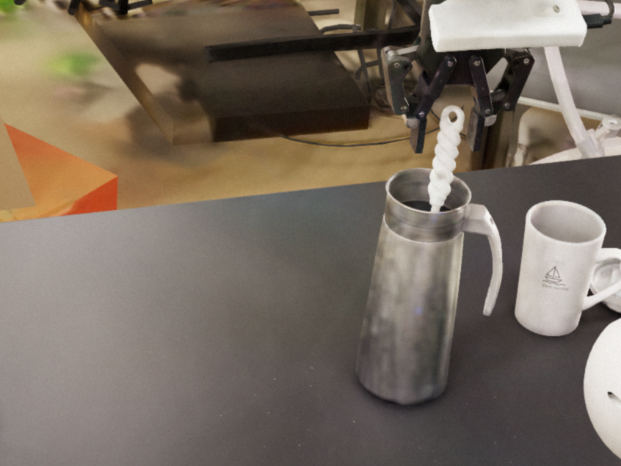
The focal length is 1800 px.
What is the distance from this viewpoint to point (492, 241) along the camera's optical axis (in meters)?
1.758

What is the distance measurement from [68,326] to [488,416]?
0.449 metres

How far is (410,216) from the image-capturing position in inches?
67.90

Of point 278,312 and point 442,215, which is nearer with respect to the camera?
point 442,215

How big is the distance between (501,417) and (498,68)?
4.553 ft

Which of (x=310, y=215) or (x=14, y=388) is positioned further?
(x=310, y=215)

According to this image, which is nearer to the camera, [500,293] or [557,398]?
[557,398]

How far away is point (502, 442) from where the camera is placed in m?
1.802

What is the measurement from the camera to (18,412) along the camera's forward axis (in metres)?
1.772

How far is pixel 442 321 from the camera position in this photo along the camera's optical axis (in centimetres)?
179.5

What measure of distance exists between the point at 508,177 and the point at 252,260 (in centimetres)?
38.7

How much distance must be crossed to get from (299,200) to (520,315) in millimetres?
326

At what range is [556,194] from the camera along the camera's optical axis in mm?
2218

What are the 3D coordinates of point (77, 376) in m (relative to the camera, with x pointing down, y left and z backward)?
(0.146, 0.237, -1.829)

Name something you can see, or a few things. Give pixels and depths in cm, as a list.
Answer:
- tall grey metallic container (385,364): 181.4 cm
- white brush (447,160): 168.3 cm
- white mug (545,300): 193.7 cm

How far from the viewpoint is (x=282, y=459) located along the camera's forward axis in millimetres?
1748

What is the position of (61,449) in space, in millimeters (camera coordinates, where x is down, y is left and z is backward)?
(208, 240, -1731)

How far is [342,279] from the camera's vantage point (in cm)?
201.8
